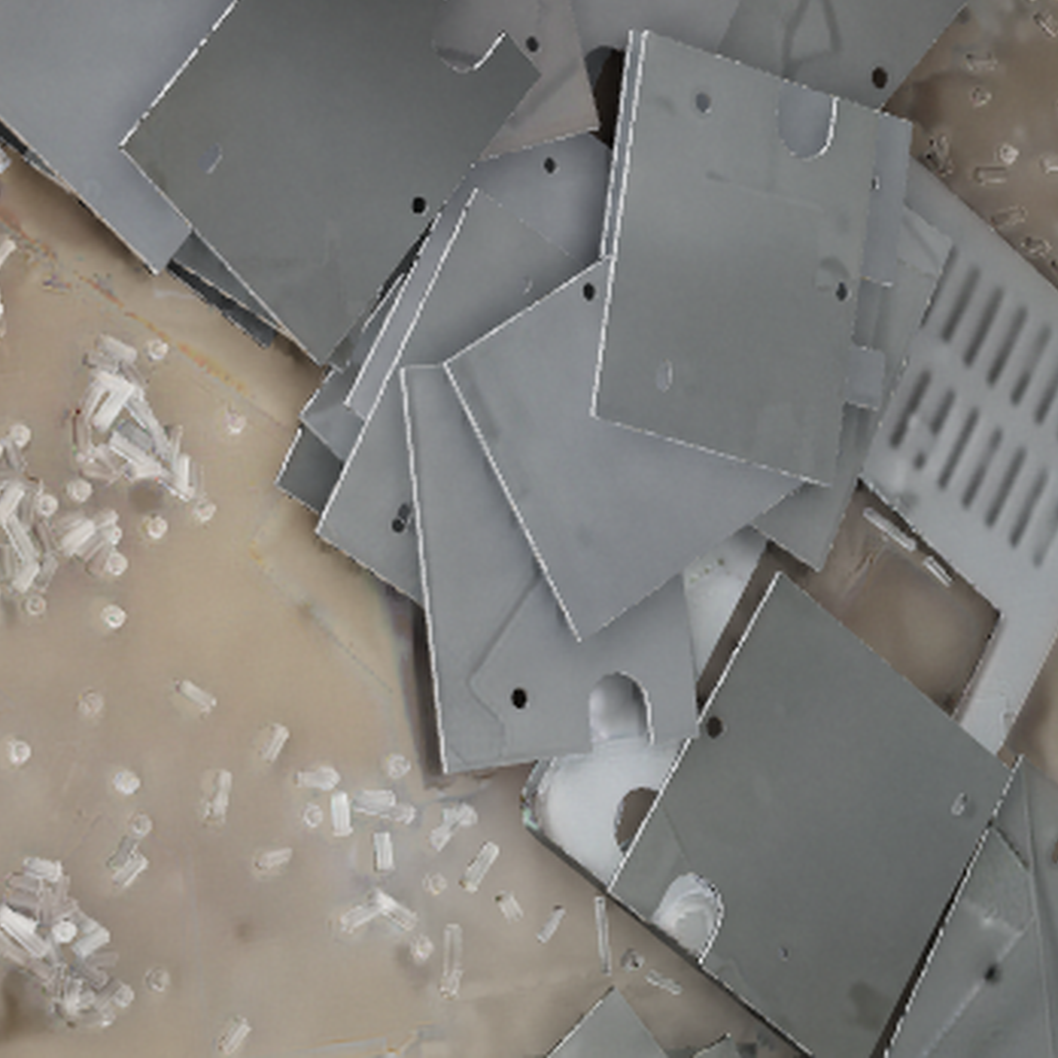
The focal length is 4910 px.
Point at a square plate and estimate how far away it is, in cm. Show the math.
Position in the image: (831, 761)
Edge pixels: (728, 990), (898, 672)
Apparent size = sqrt((898 - 728)^2 + (990 - 672)^2) = 361 px
Real size: about 7.5 cm
Depth = focal length * real size / apparent size = 4910 * 7.5 / 361 = 102.0 cm
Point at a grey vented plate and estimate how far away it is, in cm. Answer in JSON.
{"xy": [1038, 494], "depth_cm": 100.0}
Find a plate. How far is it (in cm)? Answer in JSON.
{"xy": [381, 117], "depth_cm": 91.3}
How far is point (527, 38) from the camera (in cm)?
93.5
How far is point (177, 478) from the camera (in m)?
0.90
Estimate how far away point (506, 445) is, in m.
0.92
